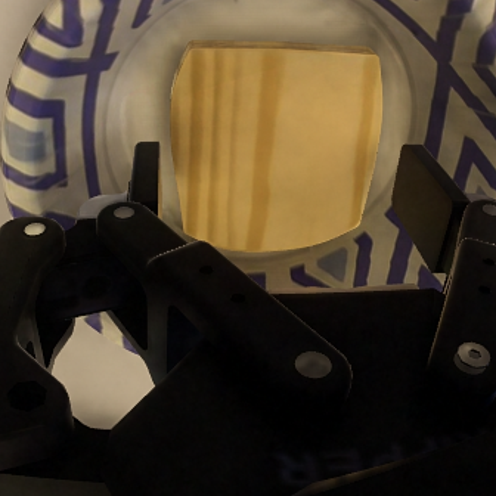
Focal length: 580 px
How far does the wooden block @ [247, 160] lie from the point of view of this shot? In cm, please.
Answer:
17.4 cm
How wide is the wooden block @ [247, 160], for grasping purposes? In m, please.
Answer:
0.064 m
